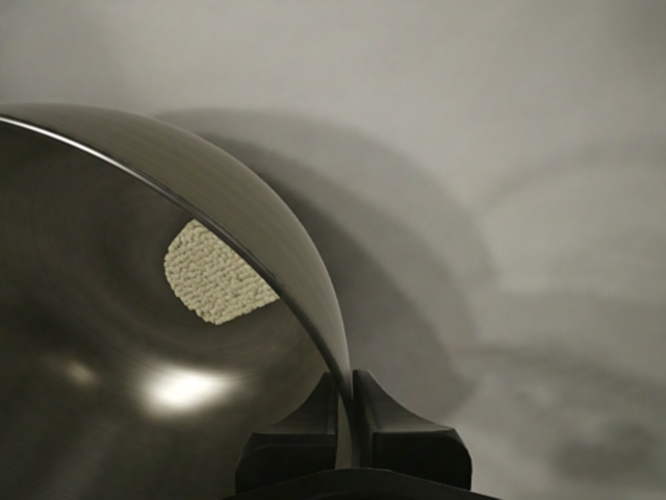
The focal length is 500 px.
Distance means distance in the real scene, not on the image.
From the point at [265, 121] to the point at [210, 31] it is 0.04 metres.
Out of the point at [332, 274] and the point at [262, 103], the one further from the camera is the point at [332, 274].
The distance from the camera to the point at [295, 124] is 0.22 metres.
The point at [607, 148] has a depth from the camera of 0.20 metres.
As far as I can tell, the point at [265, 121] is 0.22 metres from the camera.
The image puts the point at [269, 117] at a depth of 0.22 metres.
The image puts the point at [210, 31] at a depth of 0.20 metres.
